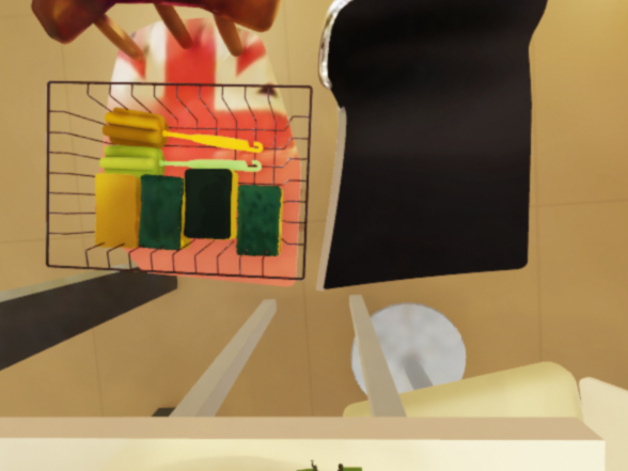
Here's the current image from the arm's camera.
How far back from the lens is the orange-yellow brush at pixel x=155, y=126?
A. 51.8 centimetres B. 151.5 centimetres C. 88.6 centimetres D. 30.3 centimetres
A
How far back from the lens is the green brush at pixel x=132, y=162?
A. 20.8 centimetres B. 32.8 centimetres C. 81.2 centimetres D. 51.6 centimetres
D
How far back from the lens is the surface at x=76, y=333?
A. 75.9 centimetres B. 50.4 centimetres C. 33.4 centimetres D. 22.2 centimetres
A
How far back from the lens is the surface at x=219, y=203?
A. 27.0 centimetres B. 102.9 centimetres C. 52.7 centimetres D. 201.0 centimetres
C
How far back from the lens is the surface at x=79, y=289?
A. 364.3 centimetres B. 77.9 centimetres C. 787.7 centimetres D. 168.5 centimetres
B
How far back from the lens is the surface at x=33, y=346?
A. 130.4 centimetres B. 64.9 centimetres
B
